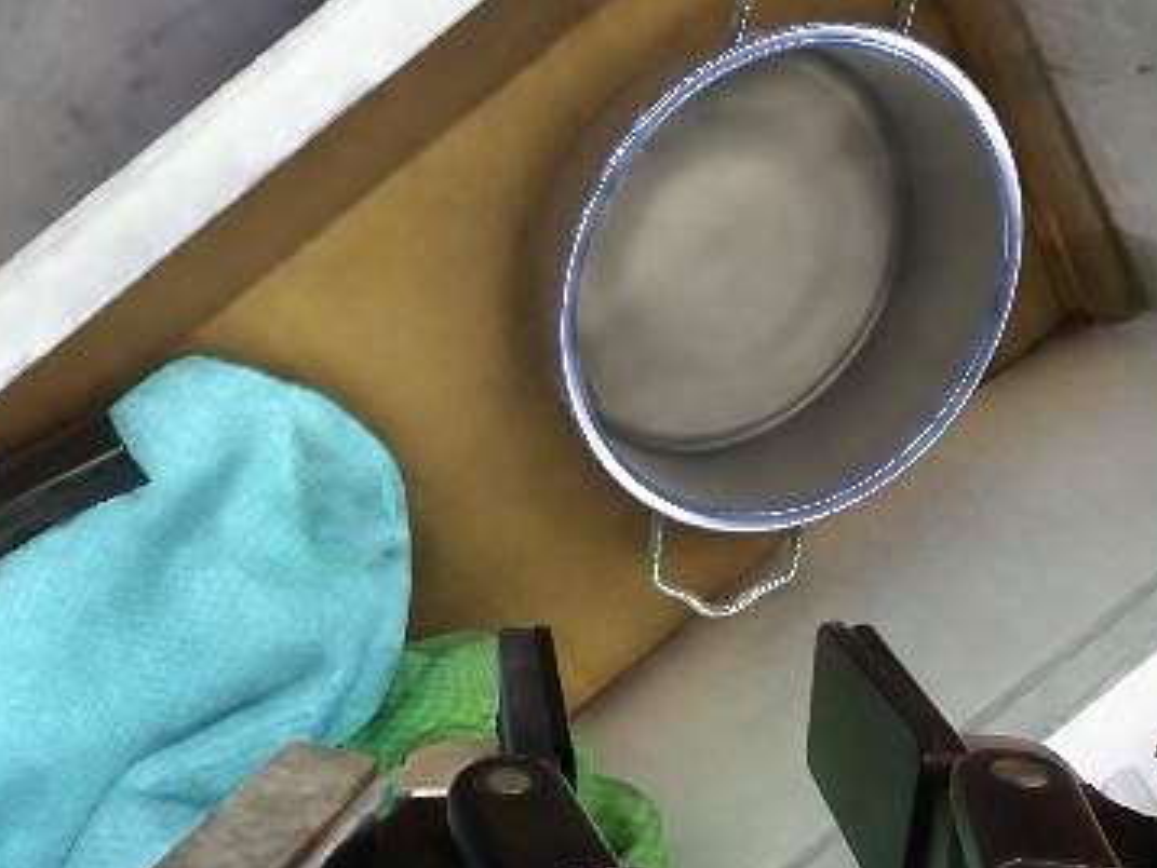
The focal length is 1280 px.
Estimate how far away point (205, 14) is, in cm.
68.2
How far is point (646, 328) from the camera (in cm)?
27.1
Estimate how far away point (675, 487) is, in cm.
26.2
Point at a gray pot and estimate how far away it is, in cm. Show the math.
Location: (737, 364)
Edge pixels: (607, 94), (962, 407)
Apparent size = sqrt((962 - 607)^2 + (407 - 94)^2) = 473 px
Actual size ≈ 9.8 cm
Distance = focal length * actual size / apparent size = 1280 * 9.8 / 473 = 26.5 cm
